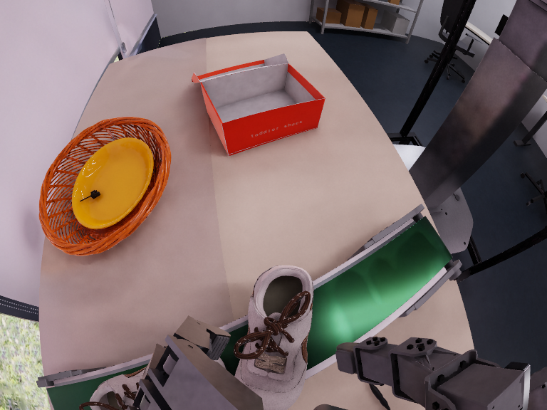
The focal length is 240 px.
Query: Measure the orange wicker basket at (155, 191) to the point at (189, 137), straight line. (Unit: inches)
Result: around 7.5 in
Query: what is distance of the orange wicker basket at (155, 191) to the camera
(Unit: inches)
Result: around 13.1 in
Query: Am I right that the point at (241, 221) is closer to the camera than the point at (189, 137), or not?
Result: yes
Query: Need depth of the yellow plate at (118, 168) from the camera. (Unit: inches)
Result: around 16.4 in
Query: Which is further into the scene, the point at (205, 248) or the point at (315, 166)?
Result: the point at (315, 166)
